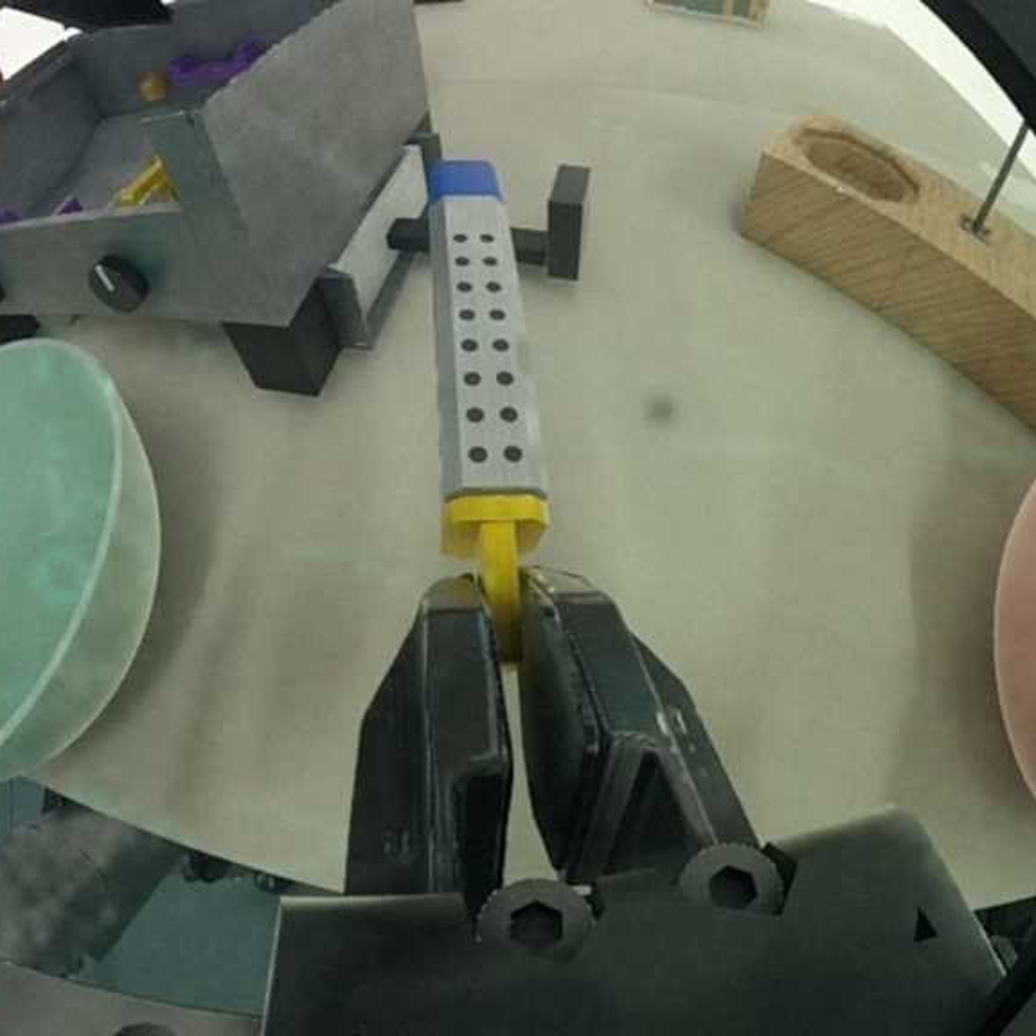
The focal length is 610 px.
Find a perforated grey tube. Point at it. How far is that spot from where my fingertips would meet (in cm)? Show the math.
Where the fingertips would meet: pixel (491, 579), depth ≈ 10.5 cm
Perforated grey tube: pixel (491, 367), depth ≈ 10.3 cm
Forward = object depth - fingertip depth = 10.3 - 10.5 = -0.2 cm
Right of the fingertips ≈ 0.0 cm
Down from the fingertips ≈ -3.7 cm
Straight-line distance = √(forward² + right² + down²) = √((-0.2)² + 0.0² + (-3.7)²) = 3.7 cm
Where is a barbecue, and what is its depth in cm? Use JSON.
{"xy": [292, 107], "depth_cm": 13.0}
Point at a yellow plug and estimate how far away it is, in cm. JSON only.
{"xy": [468, 529], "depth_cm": 9.6}
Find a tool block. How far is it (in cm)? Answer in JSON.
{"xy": [880, 231], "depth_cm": 16.0}
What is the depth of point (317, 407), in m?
0.190
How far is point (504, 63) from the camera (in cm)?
30.7
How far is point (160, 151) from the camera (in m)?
0.111
